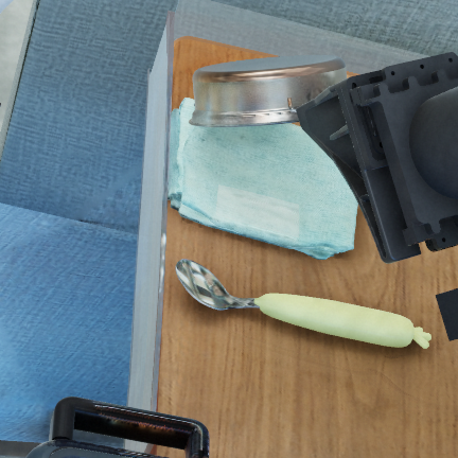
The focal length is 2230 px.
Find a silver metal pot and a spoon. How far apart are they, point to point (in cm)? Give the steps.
Silver metal pot: at (245, 84), depth ≈ 126.2 cm
Spoon: at (375, 332), depth ≈ 124.7 cm
Gap in the image plane ≈ 15.8 cm
Depth gap = 126.2 − 124.7 = 1.5 cm
Straight-line distance = √(gap in the image plane² + depth gap²) = √(15.8² + 1.5²) = 15.9 cm
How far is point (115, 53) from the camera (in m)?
1.492
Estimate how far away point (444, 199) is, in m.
1.176
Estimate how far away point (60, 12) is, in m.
1.473
